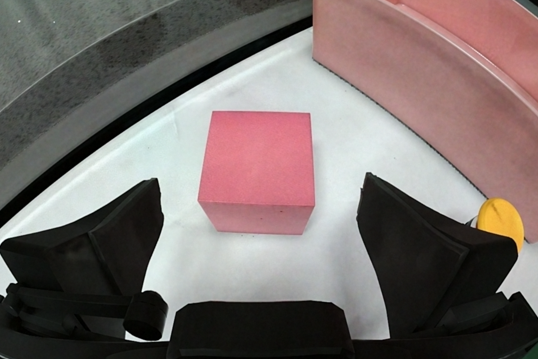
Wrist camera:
In the gripper's own frame, what is the left/right and up/down move toward the spot at x=195, y=37, in cm?
The move is 5.0 centimeters to the left and 6.6 centimeters up.

Which way is the spot at x=8, y=180 from the fingertips, left or right, and how far, in cm?
22.3 centimeters to the left, approximately.

How far forward along the gripper's axis does the pink cube seen at x=250, y=188 sit relative to the gripper's fingertips, in cm?
About 1.9 centimeters along the axis.

